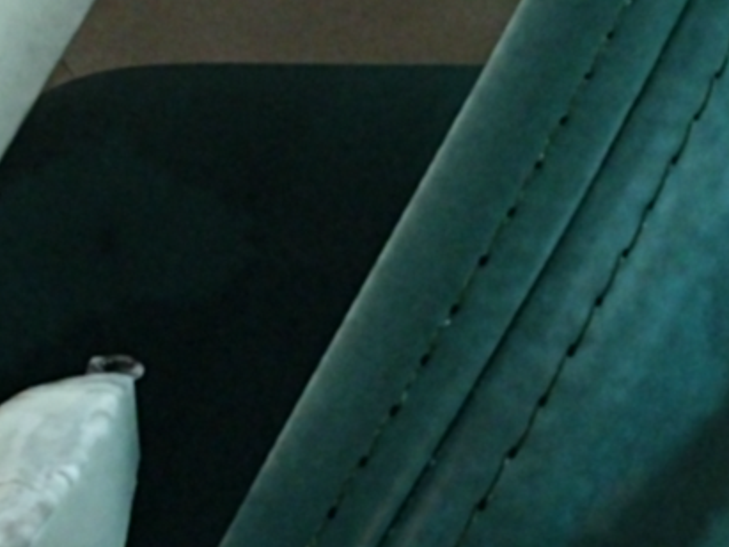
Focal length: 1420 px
Question: Quick one: the point at (22, 306) or the point at (600, 370), which is farther out from the camera?
A: the point at (600, 370) B: the point at (22, 306)
Answer: B

Question: Could you check which is nearer to the camera, the point at (454, 158) or the point at (203, 539)?
A: the point at (203, 539) B: the point at (454, 158)
Answer: B

Question: whats closer to the camera the point at (290, 112) or the point at (344, 286)
A: the point at (344, 286) B: the point at (290, 112)
Answer: A

Question: Please report the distance between the lens and the point at (492, 331).
A: 20.3cm B: 6.0cm C: 3.3cm D: 11.0cm
Answer: D

